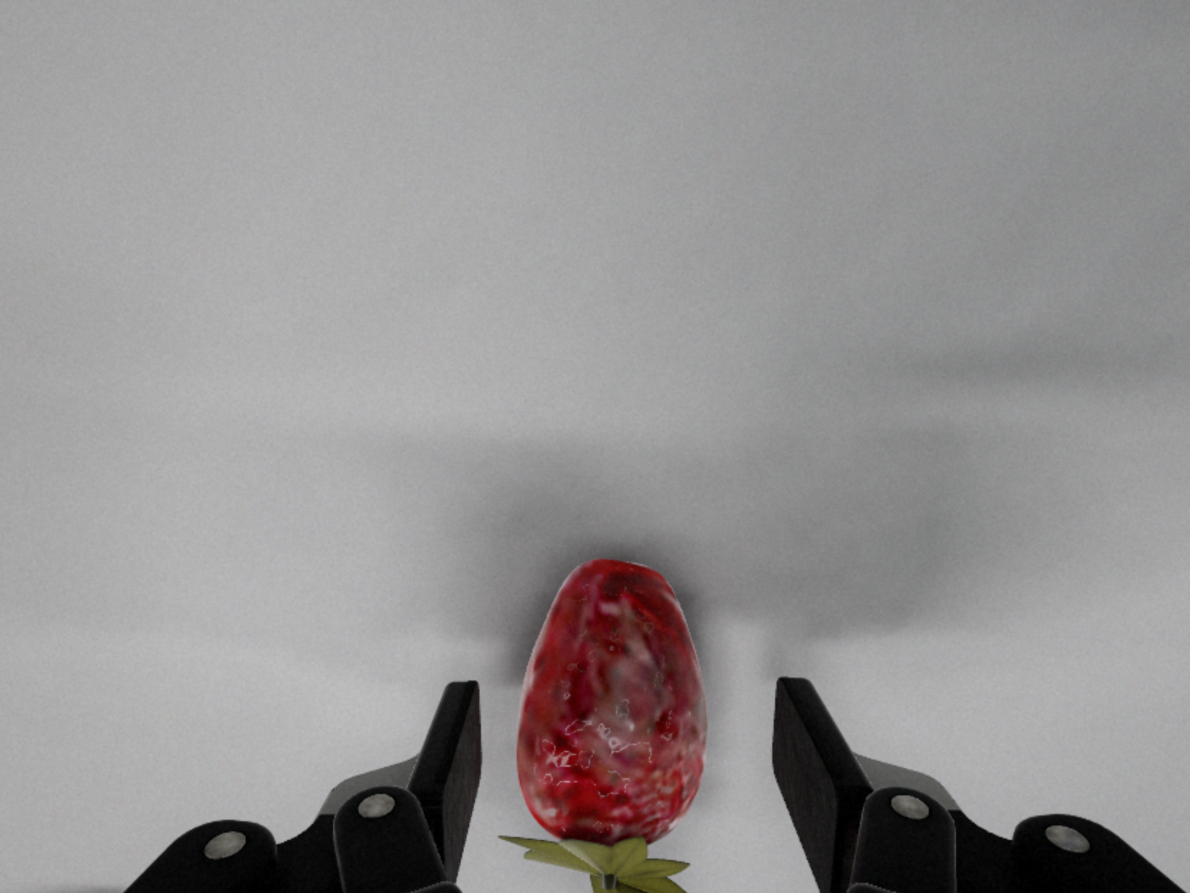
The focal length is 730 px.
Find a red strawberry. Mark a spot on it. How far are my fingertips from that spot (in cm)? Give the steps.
Where the fingertips would meet: at (625, 706), depth ~ 15.3 cm
Red strawberry: at (615, 768), depth ~ 14.2 cm
Ahead = object depth - fingertip depth = 14.2 - 15.3 = -1.1 cm
Right of the fingertips ~ -0.3 cm
Down from the fingertips ~ 0.9 cm
Straight-line distance = sqrt(ahead**2 + right**2 + down**2) = sqrt((-1.1)**2 + (-0.3)**2 + 0.9**2) = 1.5 cm
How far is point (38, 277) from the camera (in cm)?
14.7
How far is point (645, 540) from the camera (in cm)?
16.1
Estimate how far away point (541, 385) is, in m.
0.15
